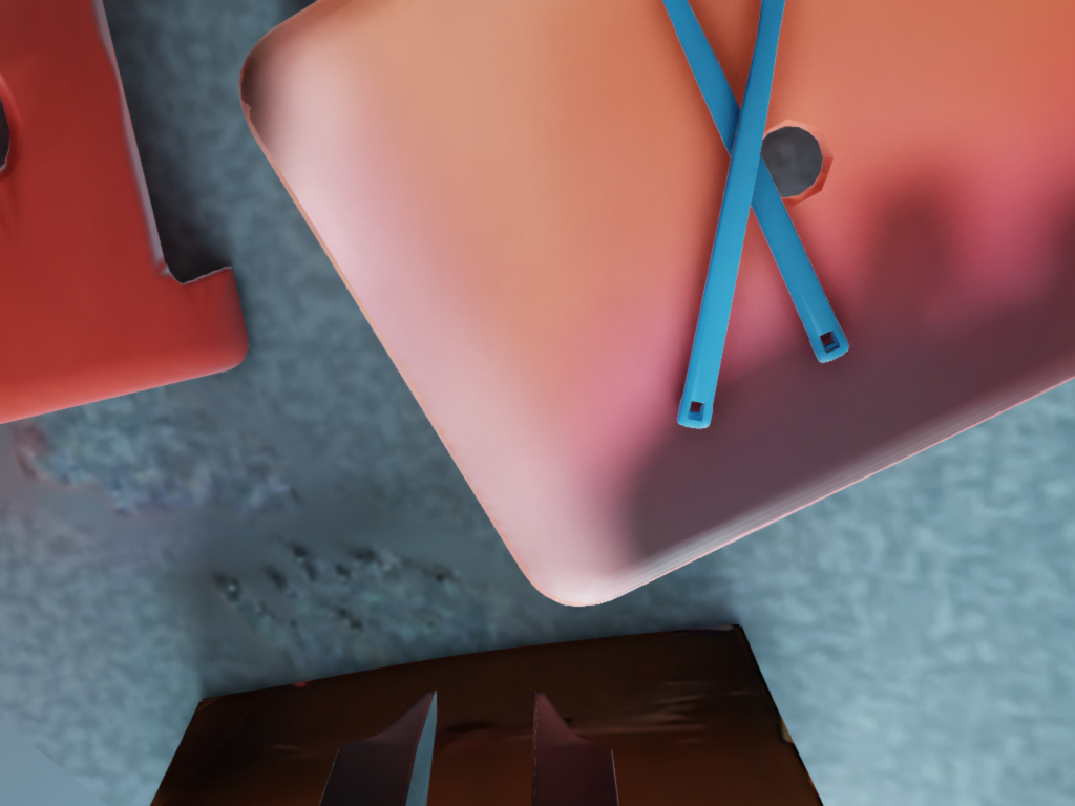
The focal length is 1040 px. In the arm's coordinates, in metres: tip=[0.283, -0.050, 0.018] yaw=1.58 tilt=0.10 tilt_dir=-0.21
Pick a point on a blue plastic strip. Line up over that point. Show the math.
Blue plastic strip: at (753, 134)
Where the gripper would land: (508, 514)
Offset right in the picture ≈ 0.059 m
Offset up in the picture ≈ 0.103 m
Picture right, in the arm's axes = (cos(yaw), sin(yaw)) = (cos(1.58), sin(1.58)) = (-0.009, 1.000)
Picture up, in the arm's axes = (-sin(yaw), cos(yaw)) = (-1.000, -0.009)
Move = offset right × picture right + offset up × picture up = 0.059 × (-0.009, 1.000) + 0.103 × (-1.000, -0.009) = (-0.104, 0.058) m
New position = tip + move = (0.283, -0.050) + (-0.104, 0.058) = (0.179, 0.008) m
Length of the move = √((-0.104)² + 0.058²) = 0.119 m
Lined up before moving (within 0.02 m)? 0.119 ≥ 0.02, so no
